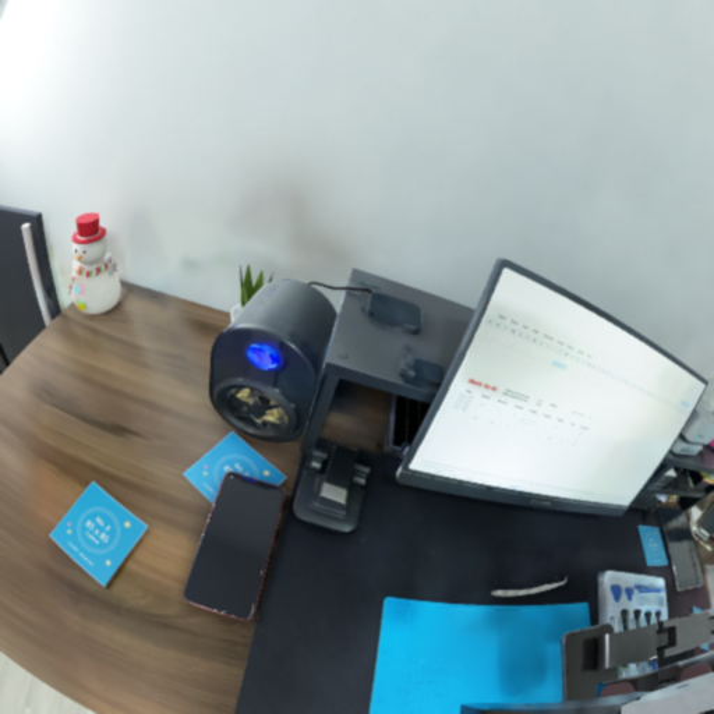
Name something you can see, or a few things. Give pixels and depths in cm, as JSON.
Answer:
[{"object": "snowman ornament", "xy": [91, 292], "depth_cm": 46.5}, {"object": "computer monitor", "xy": [569, 428], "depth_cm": 33.8}, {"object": "dark grey speaker", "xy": [260, 364], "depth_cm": 34.0}, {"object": "black phone stand", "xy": [328, 490], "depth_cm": 38.2}, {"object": "white tool tray", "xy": [660, 603], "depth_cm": 34.6}, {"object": "smartphone", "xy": [236, 578], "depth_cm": 29.6}]

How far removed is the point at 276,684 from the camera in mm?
230

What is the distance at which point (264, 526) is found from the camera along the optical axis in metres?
0.346

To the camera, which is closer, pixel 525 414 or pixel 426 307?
pixel 525 414

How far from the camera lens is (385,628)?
29.8 centimetres

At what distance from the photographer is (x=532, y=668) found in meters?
0.276

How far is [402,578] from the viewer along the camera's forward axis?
0.349 m

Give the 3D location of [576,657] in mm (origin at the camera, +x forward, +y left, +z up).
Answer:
(183, -187, -256)

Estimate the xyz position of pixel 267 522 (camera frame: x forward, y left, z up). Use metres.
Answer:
(0.350, 0.098, -0.180)

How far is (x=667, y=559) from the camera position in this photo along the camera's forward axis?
42.9 cm

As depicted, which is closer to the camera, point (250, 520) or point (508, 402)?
point (508, 402)

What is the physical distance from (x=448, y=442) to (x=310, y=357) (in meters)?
0.160

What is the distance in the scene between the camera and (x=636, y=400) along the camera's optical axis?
32.8cm

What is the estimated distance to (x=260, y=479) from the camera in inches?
15.56

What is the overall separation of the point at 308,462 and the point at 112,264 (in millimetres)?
464

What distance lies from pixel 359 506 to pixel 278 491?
9.6 centimetres

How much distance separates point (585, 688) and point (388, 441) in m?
0.386
